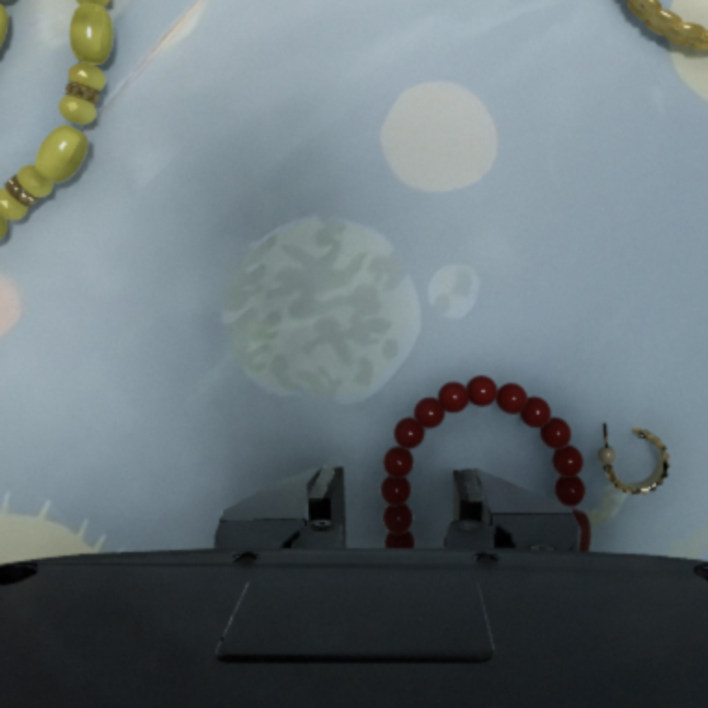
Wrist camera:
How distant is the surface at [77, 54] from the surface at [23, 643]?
I'd say 16.3 centimeters.
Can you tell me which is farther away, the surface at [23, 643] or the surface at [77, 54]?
The surface at [77, 54] is the more distant one.
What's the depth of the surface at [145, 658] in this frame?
Approximately 5.4 centimeters.
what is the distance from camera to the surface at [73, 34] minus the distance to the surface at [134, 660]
Close to 12.3 centimeters.
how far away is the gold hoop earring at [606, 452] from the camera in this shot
About 18.7 centimeters from the camera.
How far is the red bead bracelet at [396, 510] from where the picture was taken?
About 19.1 centimeters.
